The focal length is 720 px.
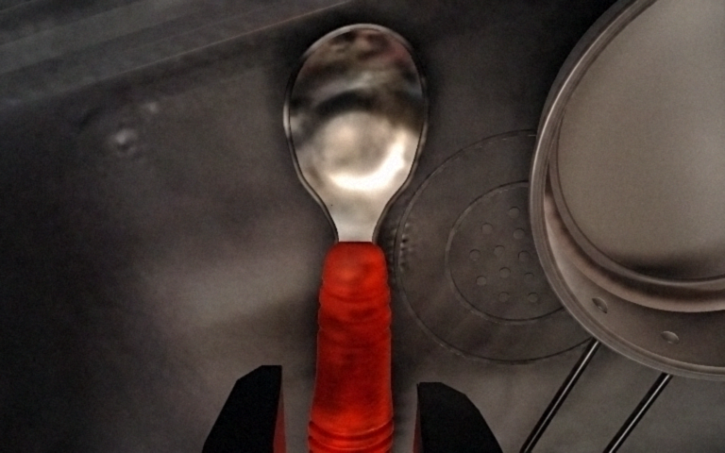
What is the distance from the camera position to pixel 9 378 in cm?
14.5

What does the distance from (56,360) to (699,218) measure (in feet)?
0.509

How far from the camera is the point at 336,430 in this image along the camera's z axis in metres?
0.186

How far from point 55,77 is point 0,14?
1.2 cm

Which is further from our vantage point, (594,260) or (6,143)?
(594,260)

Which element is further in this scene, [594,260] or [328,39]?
[594,260]

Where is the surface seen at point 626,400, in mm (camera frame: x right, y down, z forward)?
(74, 49, 202)

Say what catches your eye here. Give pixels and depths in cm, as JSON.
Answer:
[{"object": "spoon", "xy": [360, 135], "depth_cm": 16.8}]

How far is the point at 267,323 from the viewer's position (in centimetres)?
19.1

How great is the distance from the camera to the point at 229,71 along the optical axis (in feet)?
0.533

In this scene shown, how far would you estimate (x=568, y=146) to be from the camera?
0.558 ft

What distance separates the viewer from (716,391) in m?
0.201

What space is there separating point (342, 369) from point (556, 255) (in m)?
0.059

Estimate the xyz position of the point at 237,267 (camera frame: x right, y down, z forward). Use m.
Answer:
(-0.032, 0.010, 0.184)

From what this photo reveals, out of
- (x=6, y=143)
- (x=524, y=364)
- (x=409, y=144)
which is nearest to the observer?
(x=6, y=143)

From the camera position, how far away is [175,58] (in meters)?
0.154

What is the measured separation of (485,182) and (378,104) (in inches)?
1.30

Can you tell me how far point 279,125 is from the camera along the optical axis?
0.555 feet
